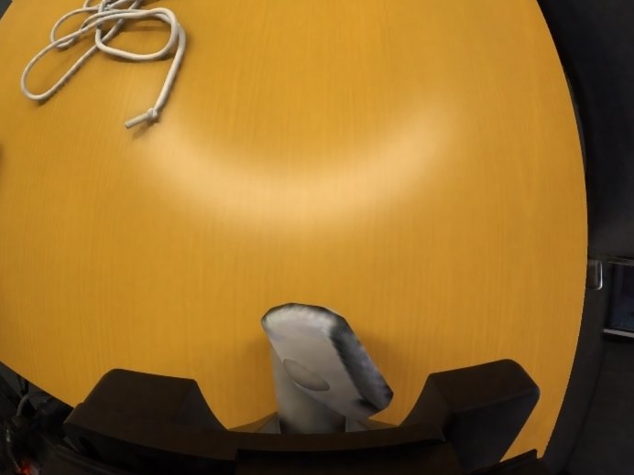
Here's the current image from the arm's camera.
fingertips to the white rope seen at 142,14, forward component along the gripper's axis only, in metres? 0.152
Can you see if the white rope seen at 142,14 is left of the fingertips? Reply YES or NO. YES.
